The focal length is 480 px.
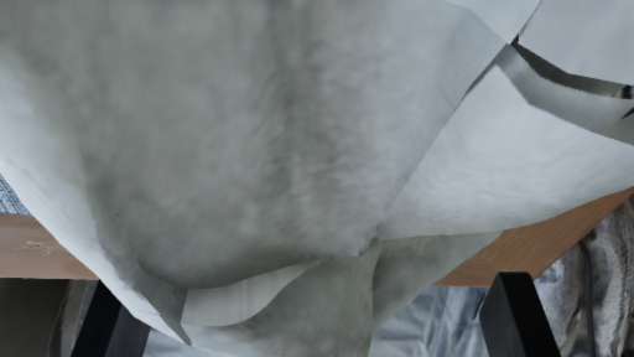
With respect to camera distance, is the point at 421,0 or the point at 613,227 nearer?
the point at 421,0

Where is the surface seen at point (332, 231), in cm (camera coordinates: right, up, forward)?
(0.3, -1.1, 9.8)

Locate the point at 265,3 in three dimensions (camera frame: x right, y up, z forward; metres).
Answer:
(-0.007, 0.025, 0.069)

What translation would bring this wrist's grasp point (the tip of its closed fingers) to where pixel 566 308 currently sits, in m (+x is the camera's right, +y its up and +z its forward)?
(0.238, -0.104, 0.326)

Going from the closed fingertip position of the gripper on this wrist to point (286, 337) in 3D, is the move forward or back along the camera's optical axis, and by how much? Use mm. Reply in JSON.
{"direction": "back", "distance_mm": 37}

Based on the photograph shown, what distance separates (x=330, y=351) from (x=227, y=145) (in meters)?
0.06

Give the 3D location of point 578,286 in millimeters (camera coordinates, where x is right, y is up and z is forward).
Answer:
(250, -103, 456)

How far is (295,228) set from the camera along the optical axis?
0.10m

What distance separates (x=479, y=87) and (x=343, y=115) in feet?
0.08

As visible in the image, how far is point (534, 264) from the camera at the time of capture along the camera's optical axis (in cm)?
26.1

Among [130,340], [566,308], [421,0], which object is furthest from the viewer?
[566,308]

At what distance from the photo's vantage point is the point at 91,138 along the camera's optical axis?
6.0 cm

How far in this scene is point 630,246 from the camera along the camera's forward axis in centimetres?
45.2

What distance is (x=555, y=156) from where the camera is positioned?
0.220 ft

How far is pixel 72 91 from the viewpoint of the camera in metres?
0.06

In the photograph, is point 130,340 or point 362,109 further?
point 130,340

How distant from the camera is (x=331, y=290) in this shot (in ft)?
0.33

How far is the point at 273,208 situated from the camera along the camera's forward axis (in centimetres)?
9.3

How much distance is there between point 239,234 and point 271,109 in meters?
0.03

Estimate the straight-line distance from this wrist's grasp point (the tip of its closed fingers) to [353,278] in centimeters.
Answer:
2.3

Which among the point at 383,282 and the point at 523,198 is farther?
the point at 383,282

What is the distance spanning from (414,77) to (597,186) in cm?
3.2

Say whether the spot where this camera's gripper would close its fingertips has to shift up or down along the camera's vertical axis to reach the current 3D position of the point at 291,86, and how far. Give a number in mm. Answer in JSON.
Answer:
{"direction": "up", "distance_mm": 34}

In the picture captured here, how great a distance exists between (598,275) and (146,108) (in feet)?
1.66

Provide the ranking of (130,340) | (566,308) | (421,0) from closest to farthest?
(421,0), (130,340), (566,308)

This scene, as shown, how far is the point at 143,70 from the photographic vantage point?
6.1 centimetres

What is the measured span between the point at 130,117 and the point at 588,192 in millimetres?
67
